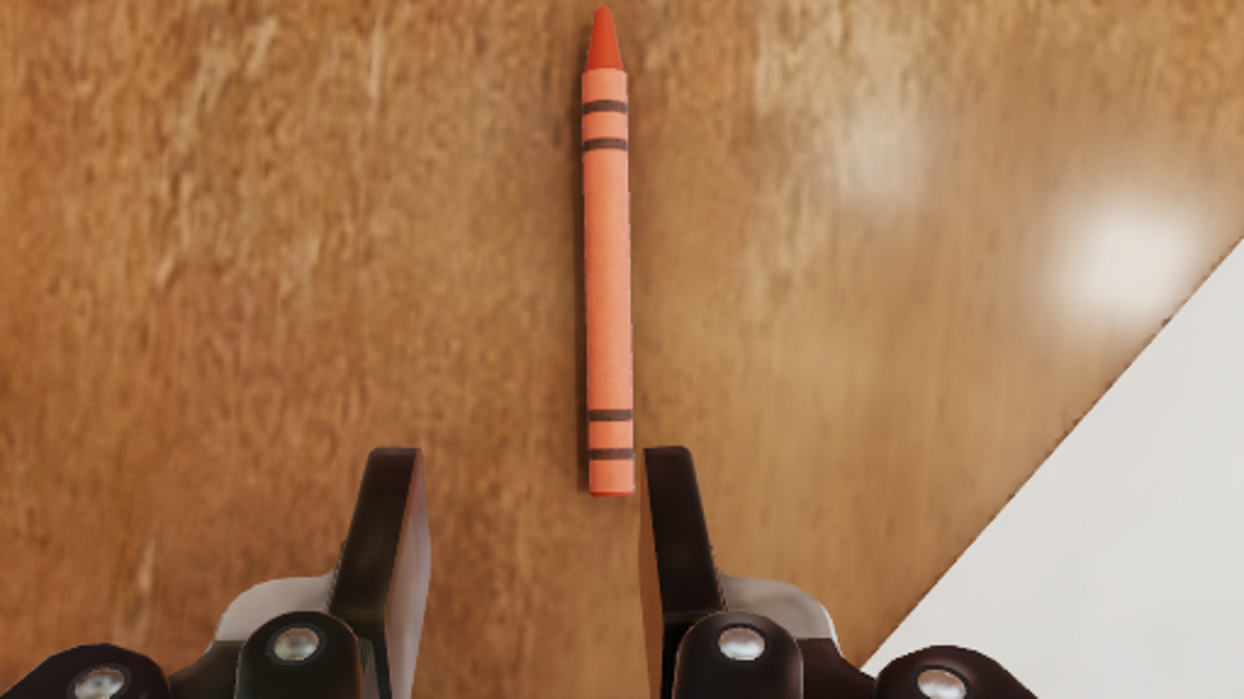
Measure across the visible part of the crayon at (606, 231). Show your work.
Real span ≈ 8.6 cm
Endpoints: (602, 7), (611, 496)
Span in pixels = √((611 − 602)² + (496 − 7)²) = 489 px
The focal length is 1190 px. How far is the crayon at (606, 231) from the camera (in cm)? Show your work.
Depth = focal length × real span ÷ span in pixels = 1190 × 8.6 ÷ 489 = 20.9 cm
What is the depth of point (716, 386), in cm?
21.7
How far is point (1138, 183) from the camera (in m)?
0.216
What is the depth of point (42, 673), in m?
0.116
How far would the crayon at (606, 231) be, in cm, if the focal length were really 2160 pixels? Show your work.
Depth = focal length × real span ÷ span in pixels = 2160 × 8.6 ÷ 489 = 38.0 cm
